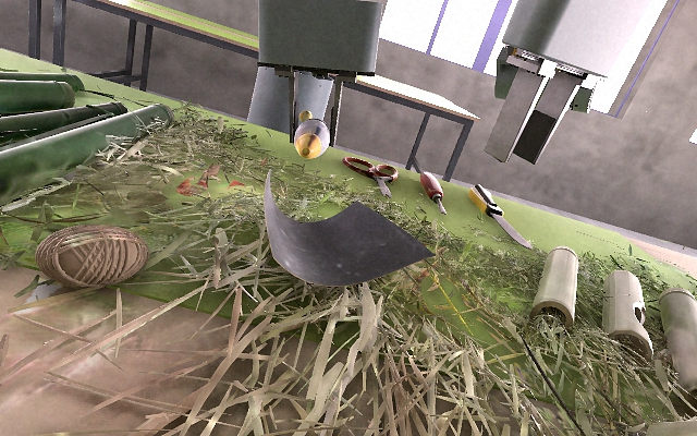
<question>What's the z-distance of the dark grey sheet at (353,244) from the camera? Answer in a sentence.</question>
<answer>From the viewpoint of this photo, the dark grey sheet at (353,244) is 34.6 centimetres away.</answer>
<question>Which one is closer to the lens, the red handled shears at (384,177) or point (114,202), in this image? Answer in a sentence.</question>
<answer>Looking at the red handled shears at (384,177) and point (114,202), the camera sits closer to point (114,202).</answer>
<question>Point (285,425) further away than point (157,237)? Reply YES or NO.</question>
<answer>NO</answer>
